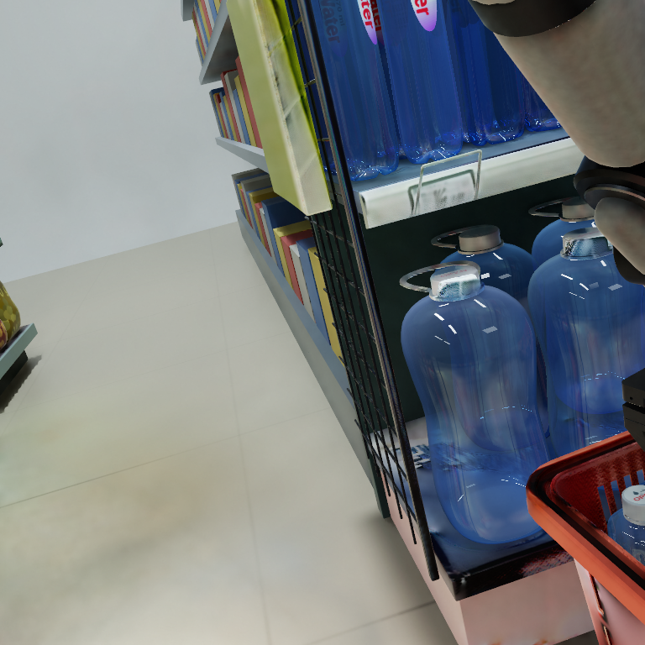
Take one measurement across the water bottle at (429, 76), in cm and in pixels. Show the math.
Actual span ≈ 6.3 cm
Opposite edges: (390, 83), (453, 72)
Span in the image = √((453 − 390)² + (83 − 72)²) = 64 px
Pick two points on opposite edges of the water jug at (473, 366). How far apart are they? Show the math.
Actual span ≈ 29.3 cm
Opposite edges: (449, 262), (515, 539)
Span in the image = √((515 − 449)² + (539 − 262)²) = 285 px
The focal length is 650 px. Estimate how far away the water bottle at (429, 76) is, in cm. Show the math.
Distance from the camera = focal length × actual span / span in the image = 650 × 6.3 / 64 = 64.0 cm
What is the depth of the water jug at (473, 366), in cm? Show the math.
Distance from the camera = focal length × actual span / span in the image = 650 × 29.3 / 285 = 66.8 cm
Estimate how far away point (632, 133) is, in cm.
31.5
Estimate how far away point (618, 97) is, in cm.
29.2
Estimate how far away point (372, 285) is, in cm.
58.2
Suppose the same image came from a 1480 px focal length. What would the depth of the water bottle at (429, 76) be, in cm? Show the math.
Distance from the camera = focal length × actual span / span in the image = 1480 × 6.3 / 64 = 145.7 cm
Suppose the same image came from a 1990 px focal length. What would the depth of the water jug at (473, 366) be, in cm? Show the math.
Distance from the camera = focal length × actual span / span in the image = 1990 × 29.3 / 285 = 204.6 cm
